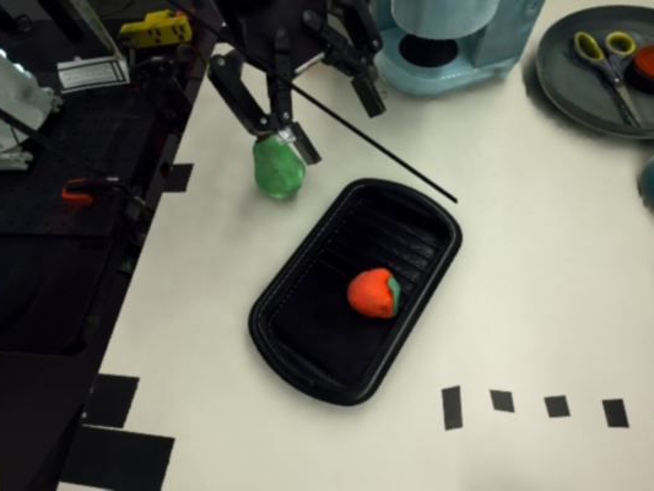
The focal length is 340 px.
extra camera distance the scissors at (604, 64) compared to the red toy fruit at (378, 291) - 0.142 m
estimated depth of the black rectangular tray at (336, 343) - 0.362 m
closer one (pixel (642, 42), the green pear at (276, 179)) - The green pear at (276, 179)
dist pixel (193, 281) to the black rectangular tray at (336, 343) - 0.192 m
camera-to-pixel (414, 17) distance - 0.340 m
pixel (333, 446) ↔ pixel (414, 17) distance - 0.434 m
